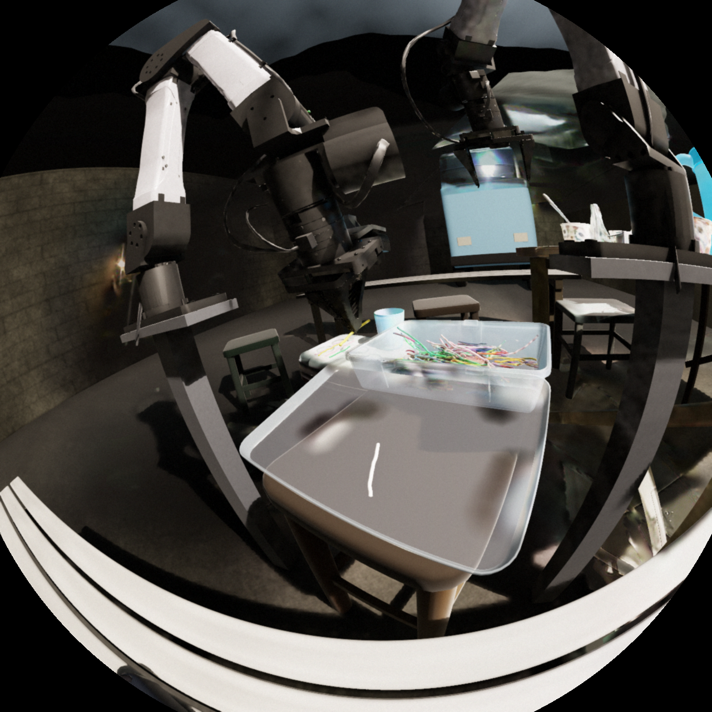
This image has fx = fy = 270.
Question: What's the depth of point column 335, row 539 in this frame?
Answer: From the lens, point column 335, row 539 is about 0.181 metres away.

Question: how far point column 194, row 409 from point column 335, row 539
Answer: The real-world distance between point column 194, row 409 and point column 335, row 539 is approximately 0.259 metres.

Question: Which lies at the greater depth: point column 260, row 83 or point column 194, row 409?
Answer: Comparing point column 260, row 83 with point column 194, row 409, the object at greater depth is point column 194, row 409.

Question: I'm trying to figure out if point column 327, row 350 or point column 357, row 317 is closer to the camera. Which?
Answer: Comparing point column 327, row 350 and point column 357, row 317, the smaller distance from the camera belongs to point column 357, row 317.

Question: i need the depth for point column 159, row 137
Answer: The distance from the camera to point column 159, row 137 comes out to 0.198 metres.

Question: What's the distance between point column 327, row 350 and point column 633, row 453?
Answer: Point column 633, row 453 lies at a distance from point column 327, row 350 of about 0.654 metres.

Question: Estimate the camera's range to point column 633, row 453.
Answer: From the lens, point column 633, row 453 is about 0.148 metres away.

